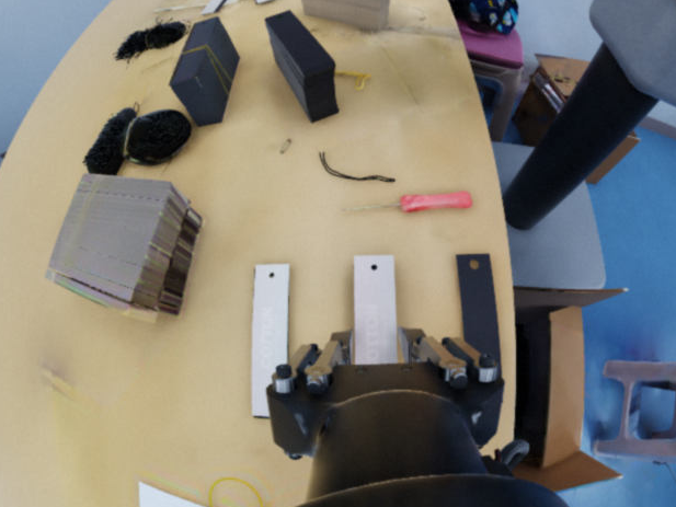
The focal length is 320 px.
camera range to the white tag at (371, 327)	22 centimeters
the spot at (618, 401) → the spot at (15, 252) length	169 centimeters
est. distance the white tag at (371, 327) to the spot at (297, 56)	25 centimeters
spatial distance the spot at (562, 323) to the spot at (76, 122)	102 centimeters
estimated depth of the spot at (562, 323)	57 centimeters
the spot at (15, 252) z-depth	32 centimeters
